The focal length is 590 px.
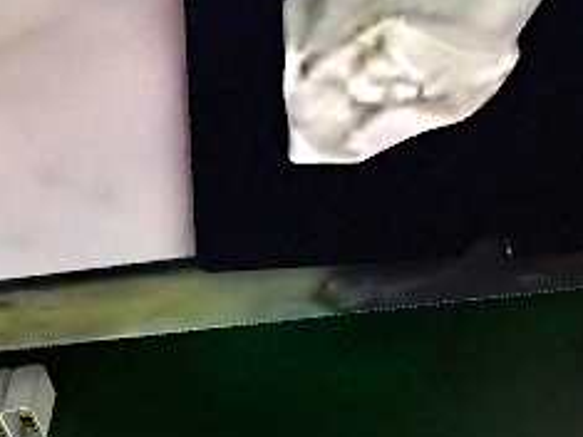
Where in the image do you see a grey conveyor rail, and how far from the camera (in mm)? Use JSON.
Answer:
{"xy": [174, 304], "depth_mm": 392}

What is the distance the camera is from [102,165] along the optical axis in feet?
1.117

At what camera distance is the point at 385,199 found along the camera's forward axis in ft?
1.249

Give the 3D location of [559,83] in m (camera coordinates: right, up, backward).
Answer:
(0.141, 0.071, -0.369)

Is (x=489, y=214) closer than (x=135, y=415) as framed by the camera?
Yes

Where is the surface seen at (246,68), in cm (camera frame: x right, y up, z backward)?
(-2.6, 7.9, -32.9)

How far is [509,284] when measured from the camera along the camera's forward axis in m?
0.434

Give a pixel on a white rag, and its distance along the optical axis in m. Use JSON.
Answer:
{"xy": [383, 6], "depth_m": 0.324}

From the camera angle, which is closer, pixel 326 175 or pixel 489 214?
pixel 326 175

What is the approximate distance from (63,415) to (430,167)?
332mm

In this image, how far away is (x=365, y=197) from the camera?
1.238ft

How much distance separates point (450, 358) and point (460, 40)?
0.825ft

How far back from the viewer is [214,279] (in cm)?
38.9

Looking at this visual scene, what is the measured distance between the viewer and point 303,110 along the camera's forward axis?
338 mm

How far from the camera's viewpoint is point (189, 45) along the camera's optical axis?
31.8cm

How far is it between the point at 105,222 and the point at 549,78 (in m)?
0.263

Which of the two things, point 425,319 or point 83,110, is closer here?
point 83,110

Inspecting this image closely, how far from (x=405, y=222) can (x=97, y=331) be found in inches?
8.52

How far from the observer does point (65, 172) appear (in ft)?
1.107
